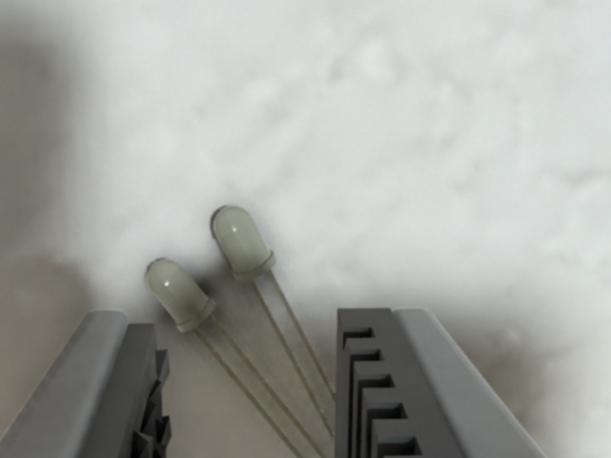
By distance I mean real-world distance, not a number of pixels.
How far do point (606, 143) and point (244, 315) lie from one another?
0.050 meters

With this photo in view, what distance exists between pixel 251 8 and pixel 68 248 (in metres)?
0.037

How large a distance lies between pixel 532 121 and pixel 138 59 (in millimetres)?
48

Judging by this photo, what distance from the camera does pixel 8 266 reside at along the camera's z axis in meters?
0.105

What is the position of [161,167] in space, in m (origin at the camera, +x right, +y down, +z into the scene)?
(-0.017, -0.008, 0.104)

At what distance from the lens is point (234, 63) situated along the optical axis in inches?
3.99

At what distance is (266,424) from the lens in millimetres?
113

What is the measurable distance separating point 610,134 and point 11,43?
7.3 cm

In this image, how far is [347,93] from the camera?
0.339ft

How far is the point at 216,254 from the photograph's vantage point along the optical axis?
107 mm

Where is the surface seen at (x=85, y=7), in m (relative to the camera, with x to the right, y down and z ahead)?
(-0.026, -0.026, 0.098)

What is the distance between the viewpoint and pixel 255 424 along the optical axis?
113mm

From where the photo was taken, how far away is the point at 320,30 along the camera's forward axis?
0.332ft

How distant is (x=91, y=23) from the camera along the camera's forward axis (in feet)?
0.324

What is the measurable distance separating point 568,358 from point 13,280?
2.82 inches

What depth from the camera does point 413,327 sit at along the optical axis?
0.205 ft

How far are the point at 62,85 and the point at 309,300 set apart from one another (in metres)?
0.040

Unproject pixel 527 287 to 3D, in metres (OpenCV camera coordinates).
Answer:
(0.028, 0.007, 0.111)
